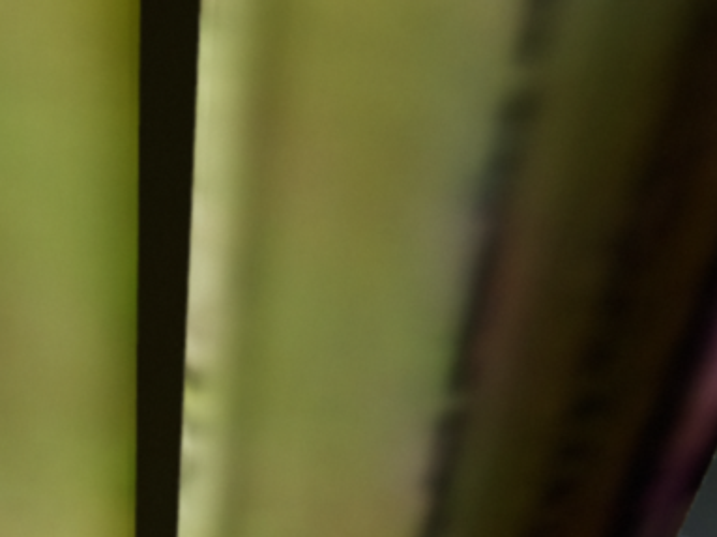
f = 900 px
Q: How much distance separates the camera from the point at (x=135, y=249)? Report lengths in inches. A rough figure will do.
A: Around 2 in.
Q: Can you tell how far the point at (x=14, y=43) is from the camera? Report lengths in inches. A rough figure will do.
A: Its depth is about 2 in.
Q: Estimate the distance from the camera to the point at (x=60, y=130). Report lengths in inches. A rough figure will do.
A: I'd estimate 2 in.
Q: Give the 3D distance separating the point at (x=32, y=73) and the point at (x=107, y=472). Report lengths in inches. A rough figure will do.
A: Close to 1 in.
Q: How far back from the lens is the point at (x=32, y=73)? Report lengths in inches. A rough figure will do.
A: 2 in, roughly.
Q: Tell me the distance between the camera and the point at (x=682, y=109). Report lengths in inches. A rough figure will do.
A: Depth: 2 in.
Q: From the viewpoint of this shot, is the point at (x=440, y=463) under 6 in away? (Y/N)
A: Y
